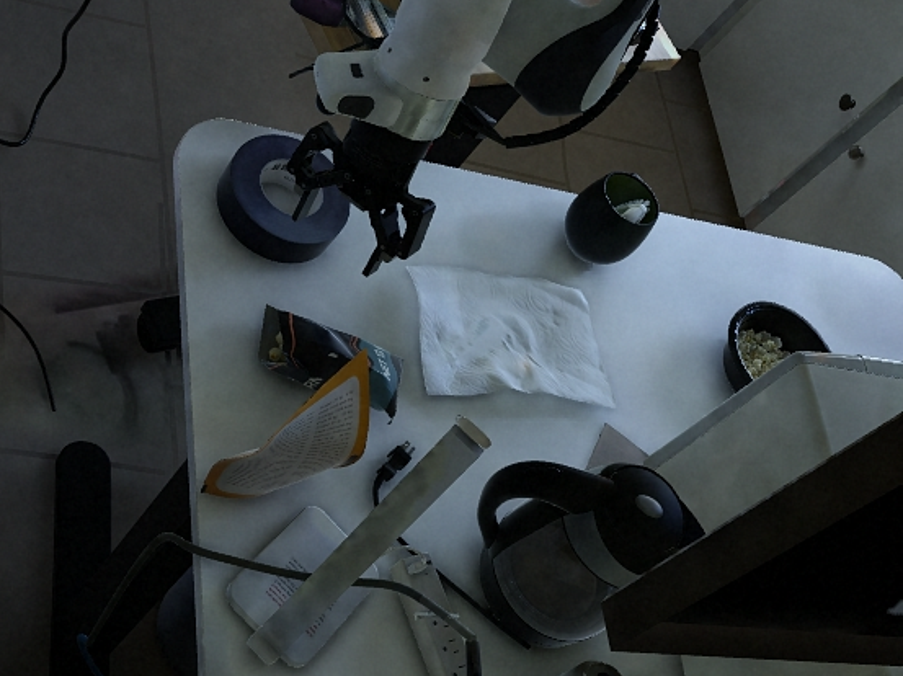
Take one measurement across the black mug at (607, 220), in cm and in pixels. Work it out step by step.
True size ≈ 12.9 cm
Edges: (575, 254), (644, 184)
Size in the image = √((644 - 575)² + (254 - 184)²) = 98 px
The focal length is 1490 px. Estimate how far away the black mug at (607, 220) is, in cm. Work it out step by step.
Distance = focal length × true size / size in the image = 1490 × 12.9 / 98 = 196.1 cm
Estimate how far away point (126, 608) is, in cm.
198.8
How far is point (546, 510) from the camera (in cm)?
155.3
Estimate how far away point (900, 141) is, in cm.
292.3
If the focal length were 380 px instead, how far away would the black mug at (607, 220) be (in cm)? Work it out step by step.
Distance = focal length × true size / size in the image = 380 × 12.9 / 98 = 50.0 cm
